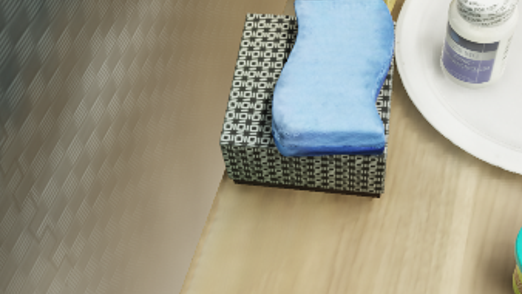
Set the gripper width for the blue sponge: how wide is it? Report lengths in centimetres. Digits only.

6.9

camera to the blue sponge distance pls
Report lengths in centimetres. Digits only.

49.7

